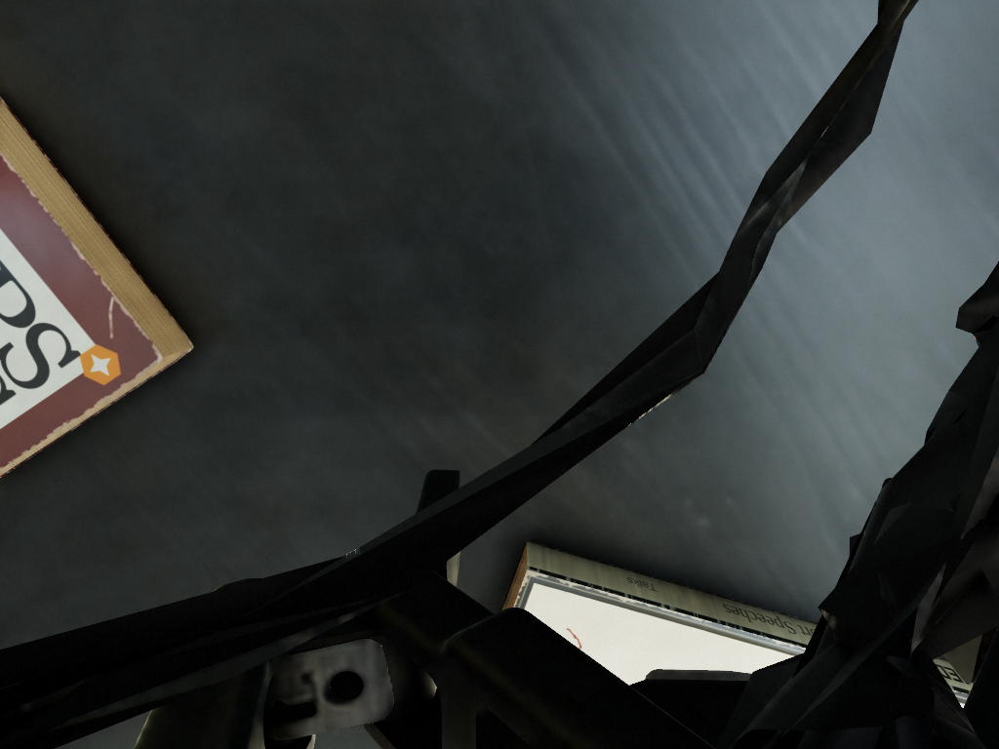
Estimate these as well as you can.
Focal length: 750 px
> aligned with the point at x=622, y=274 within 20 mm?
no
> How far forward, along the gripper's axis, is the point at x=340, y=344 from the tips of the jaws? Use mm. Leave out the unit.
37
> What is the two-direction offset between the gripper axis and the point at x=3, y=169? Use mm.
left by 148, up by 68
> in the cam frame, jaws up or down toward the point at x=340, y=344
up
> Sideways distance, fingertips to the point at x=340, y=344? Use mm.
left by 78
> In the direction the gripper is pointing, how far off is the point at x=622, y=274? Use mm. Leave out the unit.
35
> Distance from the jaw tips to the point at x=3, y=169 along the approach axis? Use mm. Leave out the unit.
21
